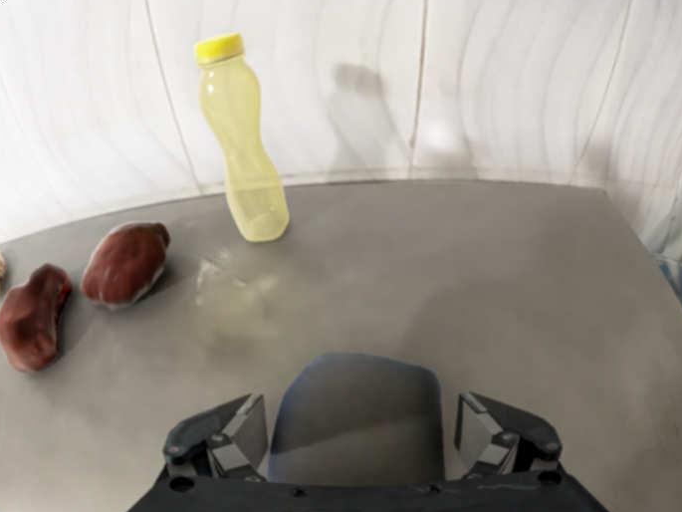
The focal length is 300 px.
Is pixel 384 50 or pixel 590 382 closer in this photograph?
pixel 590 382

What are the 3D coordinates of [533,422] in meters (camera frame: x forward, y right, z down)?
(0.079, 0.065, 0.057)

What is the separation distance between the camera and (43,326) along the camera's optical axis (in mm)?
180

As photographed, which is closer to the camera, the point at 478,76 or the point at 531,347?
the point at 531,347

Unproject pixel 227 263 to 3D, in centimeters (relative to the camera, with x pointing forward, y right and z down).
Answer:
(25.2, -9.8, 0.6)

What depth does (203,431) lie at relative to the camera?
82 millimetres

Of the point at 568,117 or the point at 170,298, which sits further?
the point at 568,117

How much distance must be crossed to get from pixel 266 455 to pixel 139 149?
0.330 meters

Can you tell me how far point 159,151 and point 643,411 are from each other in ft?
1.733

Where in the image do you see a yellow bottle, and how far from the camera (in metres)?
(225, 80), 0.158 metres

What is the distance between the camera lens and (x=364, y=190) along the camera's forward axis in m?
0.310

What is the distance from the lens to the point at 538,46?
21.1cm

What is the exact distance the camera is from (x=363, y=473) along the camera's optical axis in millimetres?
105

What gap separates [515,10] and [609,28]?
136 mm

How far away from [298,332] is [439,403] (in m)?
0.113

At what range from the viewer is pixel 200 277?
243 millimetres

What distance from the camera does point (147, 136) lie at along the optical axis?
0.273 meters

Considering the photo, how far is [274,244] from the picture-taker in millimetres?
264
